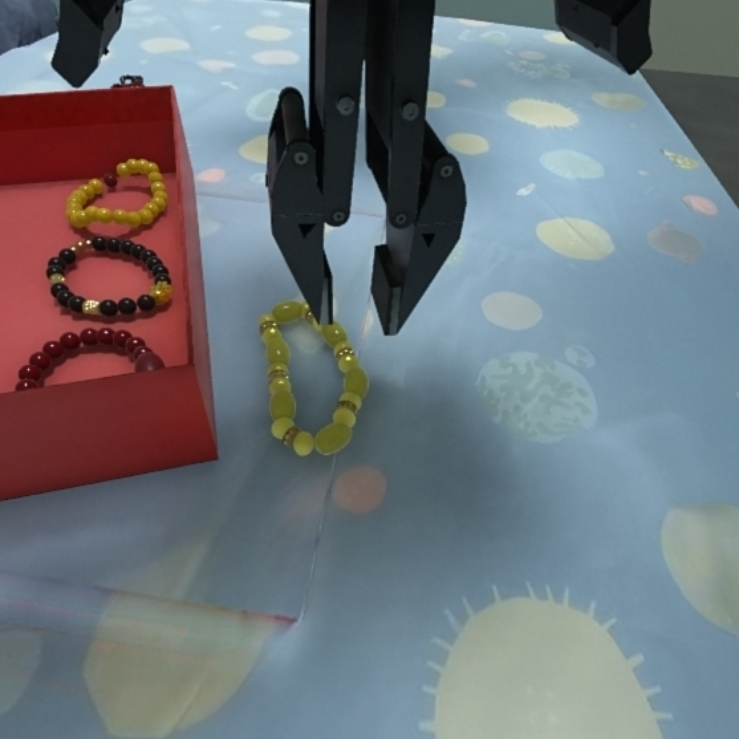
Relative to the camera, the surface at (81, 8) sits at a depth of 94 millimetres.
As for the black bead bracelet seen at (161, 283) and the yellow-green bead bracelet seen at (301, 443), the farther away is the black bead bracelet.
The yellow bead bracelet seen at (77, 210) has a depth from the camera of 275 millimetres.
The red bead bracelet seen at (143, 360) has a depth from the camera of 193 millimetres.
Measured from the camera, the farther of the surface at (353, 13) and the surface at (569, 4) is the surface at (569, 4).
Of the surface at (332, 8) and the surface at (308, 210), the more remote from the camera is the surface at (308, 210).
